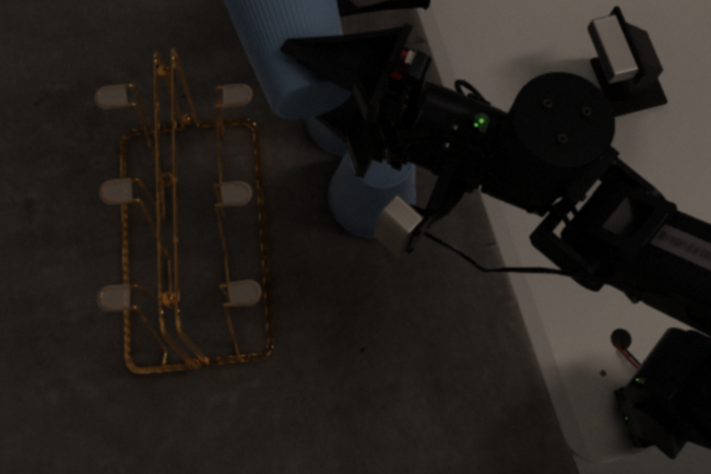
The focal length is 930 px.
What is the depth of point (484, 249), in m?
0.881
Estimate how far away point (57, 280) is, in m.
0.837
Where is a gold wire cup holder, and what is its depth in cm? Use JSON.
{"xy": [107, 294], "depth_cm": 69.3}
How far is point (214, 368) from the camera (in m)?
0.823
